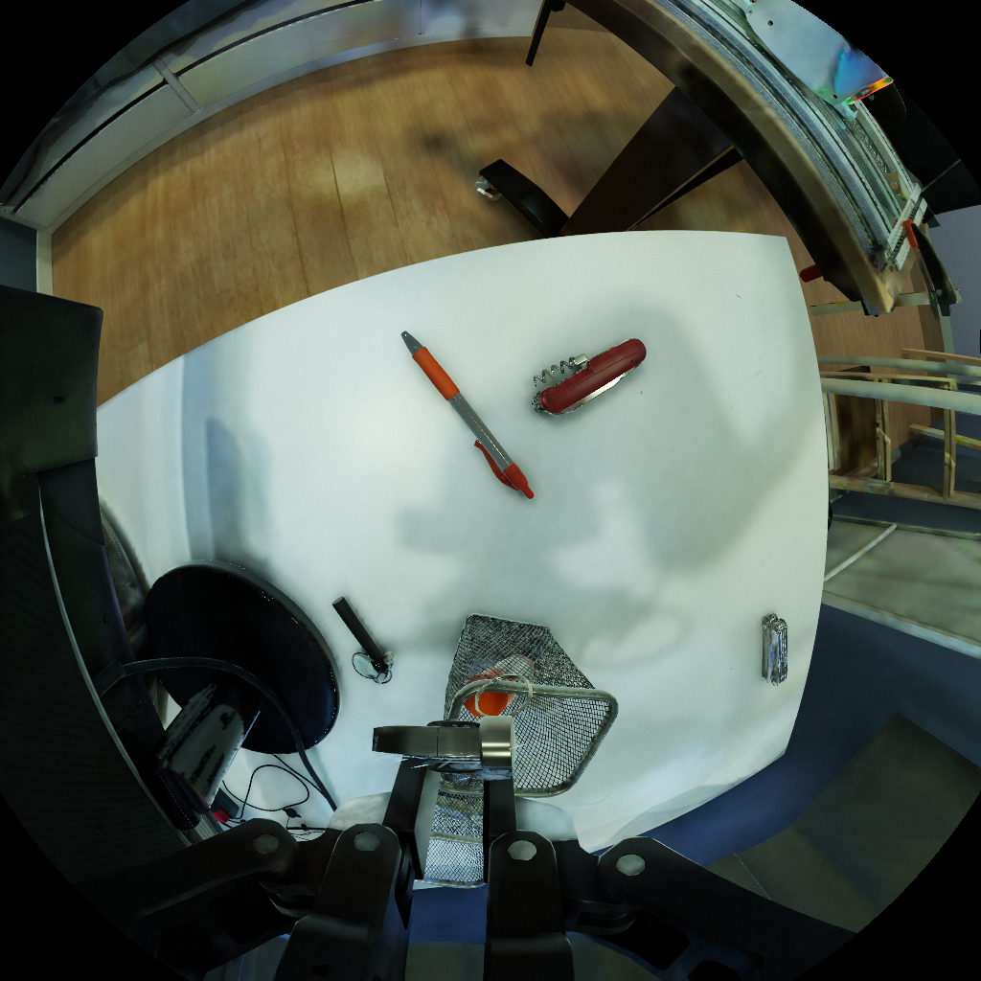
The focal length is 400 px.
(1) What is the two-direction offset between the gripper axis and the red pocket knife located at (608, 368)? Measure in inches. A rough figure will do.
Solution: right 4, up 6
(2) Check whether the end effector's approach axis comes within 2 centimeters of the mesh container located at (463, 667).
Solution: no
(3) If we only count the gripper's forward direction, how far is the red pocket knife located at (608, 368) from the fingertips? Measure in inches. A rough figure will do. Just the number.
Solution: 7
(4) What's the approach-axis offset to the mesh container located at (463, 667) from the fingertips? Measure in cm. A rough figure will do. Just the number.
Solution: 13
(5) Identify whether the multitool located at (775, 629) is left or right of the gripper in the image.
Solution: right
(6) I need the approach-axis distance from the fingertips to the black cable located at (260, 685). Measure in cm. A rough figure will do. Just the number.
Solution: 15
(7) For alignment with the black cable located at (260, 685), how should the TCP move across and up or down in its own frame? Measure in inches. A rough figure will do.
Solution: left 7, down 3
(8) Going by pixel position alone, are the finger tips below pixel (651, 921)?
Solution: no
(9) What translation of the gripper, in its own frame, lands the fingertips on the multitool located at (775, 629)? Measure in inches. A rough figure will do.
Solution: right 12, down 3, forward 9
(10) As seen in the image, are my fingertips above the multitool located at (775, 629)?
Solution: no
